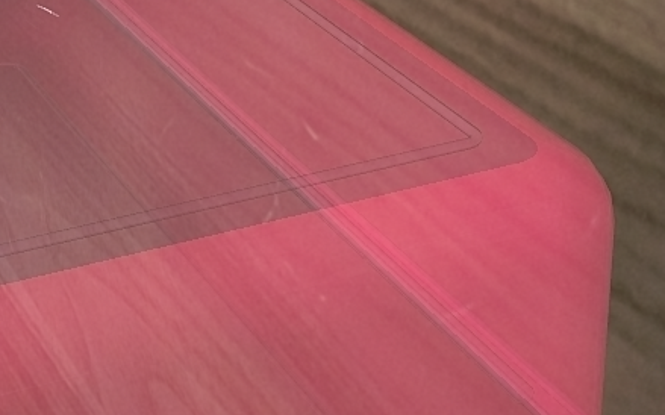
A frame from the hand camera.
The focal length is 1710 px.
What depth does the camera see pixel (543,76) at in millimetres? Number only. 302
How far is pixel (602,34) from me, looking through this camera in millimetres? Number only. 289
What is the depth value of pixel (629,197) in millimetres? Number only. 283
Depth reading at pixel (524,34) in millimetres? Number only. 306
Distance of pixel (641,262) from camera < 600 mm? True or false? true
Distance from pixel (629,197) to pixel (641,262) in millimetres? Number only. 11
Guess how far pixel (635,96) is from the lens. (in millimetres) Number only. 282
